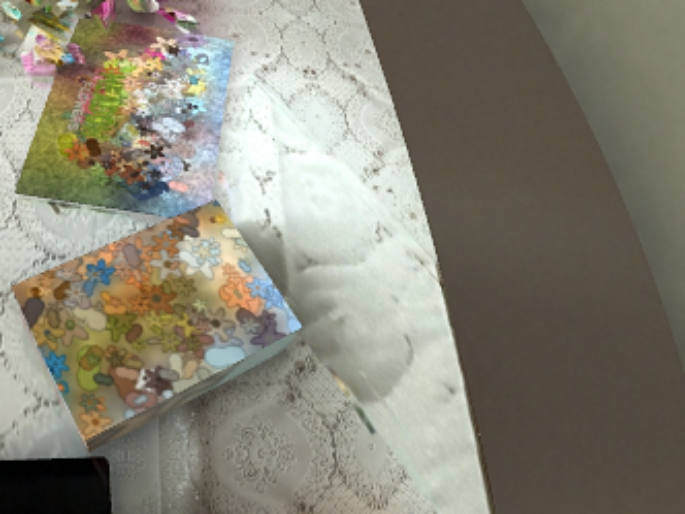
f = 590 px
Prompt: Estimate the distance between the camera and the jigsaw puzzle at 100,149.
Response: 61.4 centimeters.

Prompt: Estimate the distance between the camera and the spot at pixel 93,391.
Response: 44.0 centimeters.

Prompt: Estimate the distance between the camera and the cardboard box at 141,300.
Response: 49.3 centimeters.

